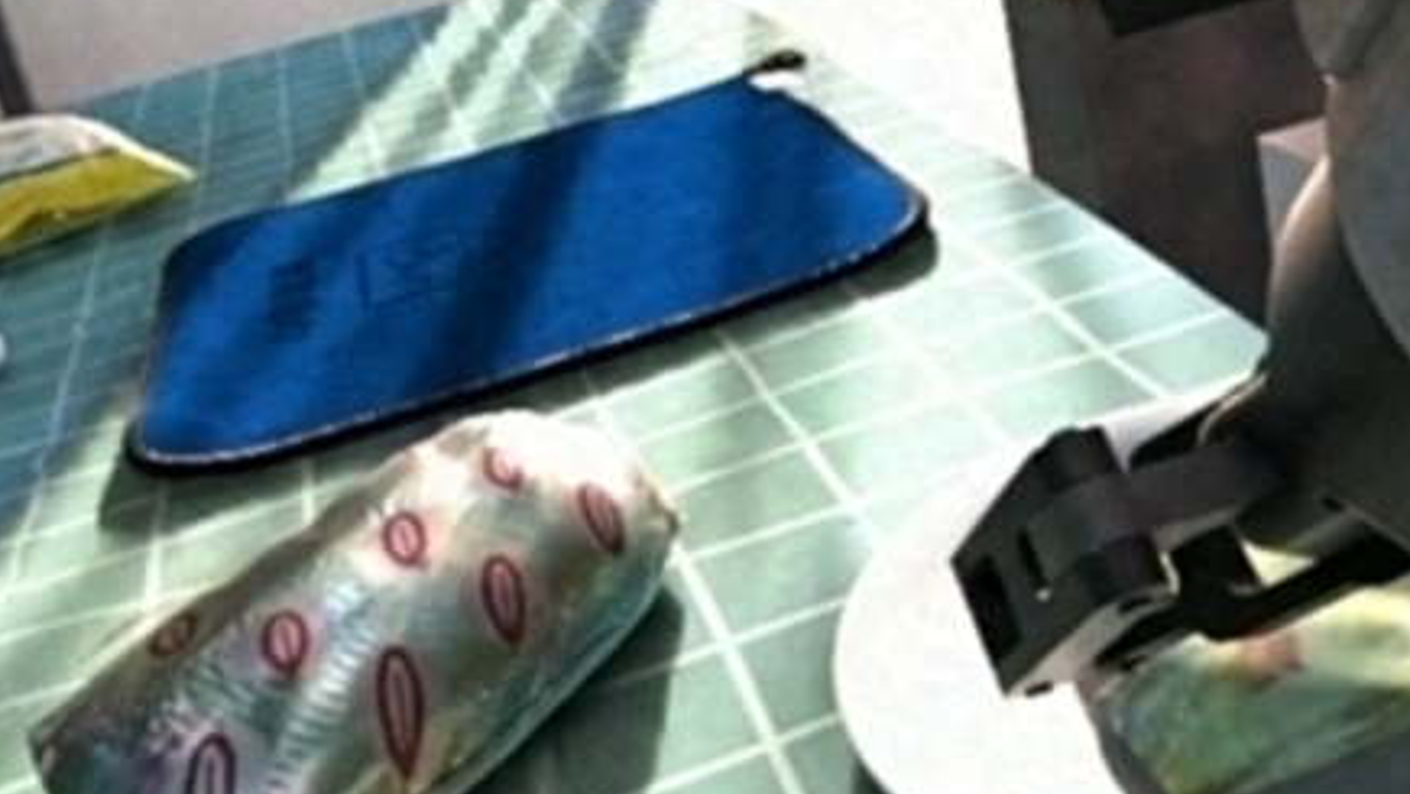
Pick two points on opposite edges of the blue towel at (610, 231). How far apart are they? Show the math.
Real span ≈ 29.8 cm
Opposite edges: (139, 377), (871, 152)
Apparent span = √((871 - 139)² + (377 - 152)²) = 766 px
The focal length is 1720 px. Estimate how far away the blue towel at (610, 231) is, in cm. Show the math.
Distance = focal length × real span / apparent span = 1720 × 29.8 / 766 = 66.9 cm
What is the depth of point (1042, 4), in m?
0.97
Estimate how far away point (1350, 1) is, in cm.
18.1
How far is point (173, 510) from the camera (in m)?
0.55
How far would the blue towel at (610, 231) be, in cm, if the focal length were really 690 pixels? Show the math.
Distance = focal length × real span / apparent span = 690 × 29.8 / 766 = 26.8 cm
